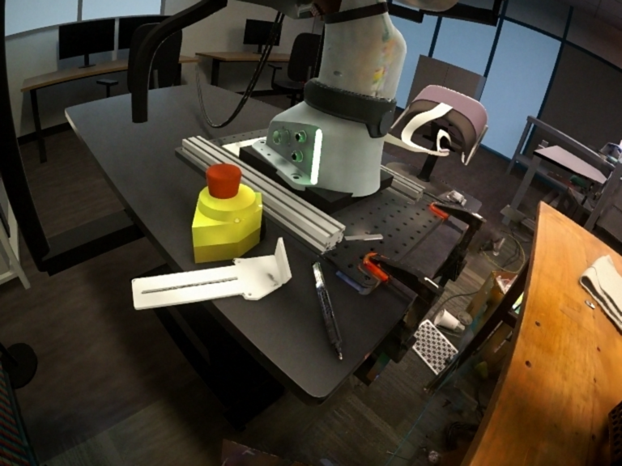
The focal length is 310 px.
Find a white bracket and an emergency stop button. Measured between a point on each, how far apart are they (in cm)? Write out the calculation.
White bracket: at (275, 272), depth ≈ 34.7 cm
Emergency stop button: at (243, 228), depth ≈ 34.2 cm
Gap in the image plane ≈ 6.1 cm
Depth gap = 34.7 − 34.2 = 0.5 cm
Distance = √(gap in the image plane² + depth gap²) = √(6.1² + 0.5²) = 6.1 cm
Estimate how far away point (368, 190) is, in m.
0.436
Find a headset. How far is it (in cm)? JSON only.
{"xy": [436, 108], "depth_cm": 54.1}
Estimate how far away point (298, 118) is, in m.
0.415
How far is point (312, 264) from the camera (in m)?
0.363
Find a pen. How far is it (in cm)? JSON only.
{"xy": [330, 316], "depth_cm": 30.1}
